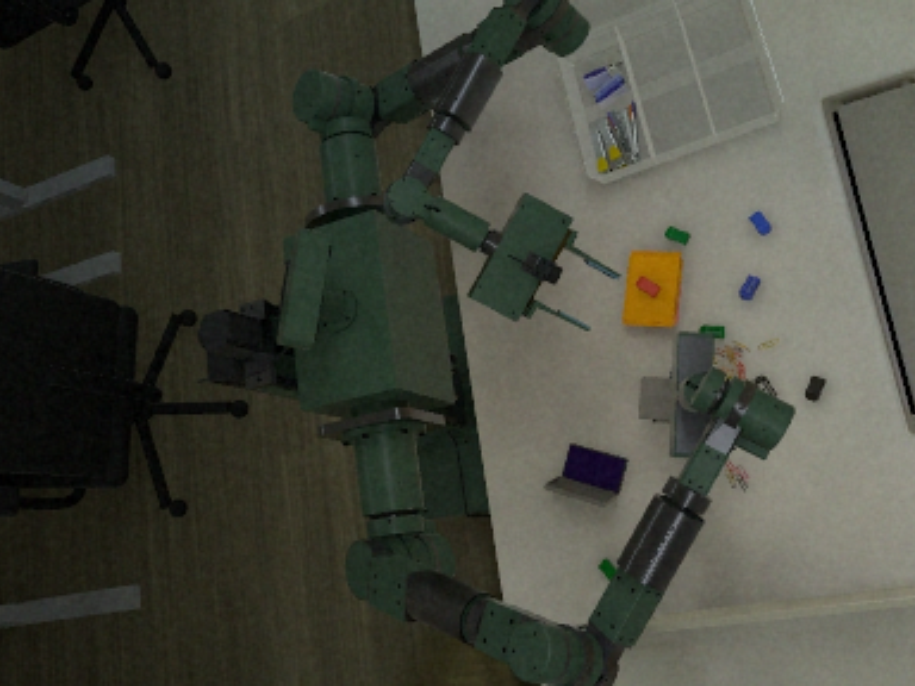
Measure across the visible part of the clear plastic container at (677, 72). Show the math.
Actual span ≈ 30.2 cm
Opposite edges: (569, 113), (764, 43)
Span in pixels = √((764 - 569)² + (113 - 43)²) = 207 px
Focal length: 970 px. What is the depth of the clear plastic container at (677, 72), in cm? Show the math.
Distance = focal length · actual span / span in pixels = 970 · 30.2 / 207 = 141.5 cm
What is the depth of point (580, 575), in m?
1.482
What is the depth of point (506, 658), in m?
1.098
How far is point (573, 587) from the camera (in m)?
1.484
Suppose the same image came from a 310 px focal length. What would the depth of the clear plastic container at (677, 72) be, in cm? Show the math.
Distance = focal length · actual span / span in pixels = 310 · 30.2 / 207 = 45.2 cm
